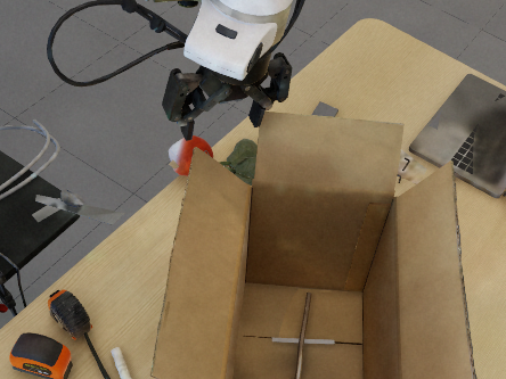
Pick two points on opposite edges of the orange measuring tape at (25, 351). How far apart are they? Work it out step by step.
Actual size ≈ 9.5 cm
Opposite edges: (12, 347), (72, 365)
Size in pixels = √((72 − 12)² + (365 − 347)²) = 63 px
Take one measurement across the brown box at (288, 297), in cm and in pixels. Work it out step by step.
Actual size ≈ 34.0 cm
Opposite edges: (165, 288), (468, 312)
Size in pixels = √((468 − 165)² + (312 − 288)²) = 304 px
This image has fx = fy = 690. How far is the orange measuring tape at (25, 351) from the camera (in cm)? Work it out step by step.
Distance = focal length × actual size / size in pixels = 690 × 9.5 / 63 = 104.0 cm
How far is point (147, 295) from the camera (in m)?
1.13
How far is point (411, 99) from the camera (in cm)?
146.9
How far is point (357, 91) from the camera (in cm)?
146.5
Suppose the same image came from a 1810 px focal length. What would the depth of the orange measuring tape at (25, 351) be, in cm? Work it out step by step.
Distance = focal length × actual size / size in pixels = 1810 × 9.5 / 63 = 272.9 cm
